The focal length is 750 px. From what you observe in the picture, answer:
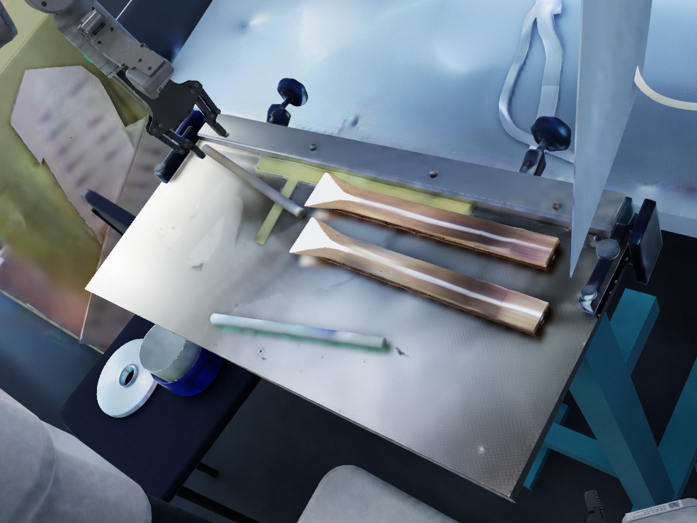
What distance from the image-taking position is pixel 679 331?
1522 mm

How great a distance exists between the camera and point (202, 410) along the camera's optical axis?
133.1 cm

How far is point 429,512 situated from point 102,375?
0.677 meters

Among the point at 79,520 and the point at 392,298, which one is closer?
the point at 79,520

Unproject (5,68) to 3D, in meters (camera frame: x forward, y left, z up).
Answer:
(1.522, 0.693, 0.390)

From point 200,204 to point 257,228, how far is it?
0.120m

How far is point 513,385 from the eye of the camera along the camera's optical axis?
68.8 cm

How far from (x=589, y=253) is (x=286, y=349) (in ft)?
1.094

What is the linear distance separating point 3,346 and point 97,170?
1060 millimetres

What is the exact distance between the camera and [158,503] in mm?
773

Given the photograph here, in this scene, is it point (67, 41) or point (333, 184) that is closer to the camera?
point (333, 184)

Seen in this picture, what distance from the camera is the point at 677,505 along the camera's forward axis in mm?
382

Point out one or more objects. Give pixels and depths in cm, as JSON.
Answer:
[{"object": "long brown strip", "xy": [453, 233], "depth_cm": 79.1}, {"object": "long thin rod", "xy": [228, 165], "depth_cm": 101.8}, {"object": "thin rectangular panel", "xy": [602, 110], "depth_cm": 52.5}]

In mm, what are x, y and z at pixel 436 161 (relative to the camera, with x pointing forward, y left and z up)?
(857, -101, 114)

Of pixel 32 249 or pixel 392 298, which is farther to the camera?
pixel 32 249

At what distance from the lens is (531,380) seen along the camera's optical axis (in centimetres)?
68.3

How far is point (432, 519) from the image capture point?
1.285 metres

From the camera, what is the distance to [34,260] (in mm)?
1675
